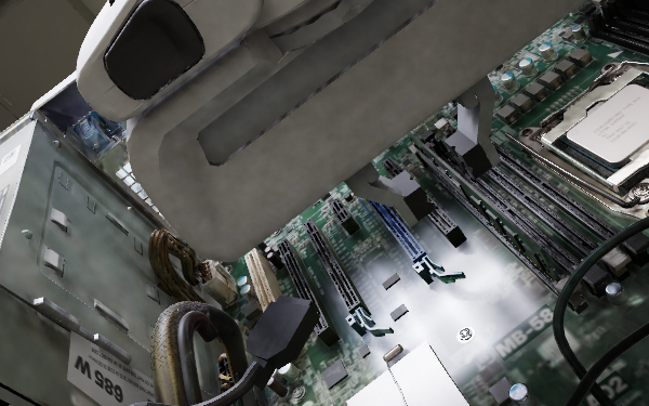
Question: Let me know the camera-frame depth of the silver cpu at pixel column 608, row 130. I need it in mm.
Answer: Around 296 millimeters

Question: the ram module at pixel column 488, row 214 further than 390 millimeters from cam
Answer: No

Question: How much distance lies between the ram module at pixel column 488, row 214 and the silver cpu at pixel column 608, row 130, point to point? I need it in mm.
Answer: Around 74 millimeters

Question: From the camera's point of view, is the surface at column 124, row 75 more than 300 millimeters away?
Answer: No

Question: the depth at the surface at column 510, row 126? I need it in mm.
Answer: Around 353 millimeters

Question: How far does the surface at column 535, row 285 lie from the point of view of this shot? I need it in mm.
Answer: Around 271 millimeters

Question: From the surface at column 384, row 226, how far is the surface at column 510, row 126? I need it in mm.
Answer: Around 91 millimeters

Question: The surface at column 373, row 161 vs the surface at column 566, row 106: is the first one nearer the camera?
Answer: No

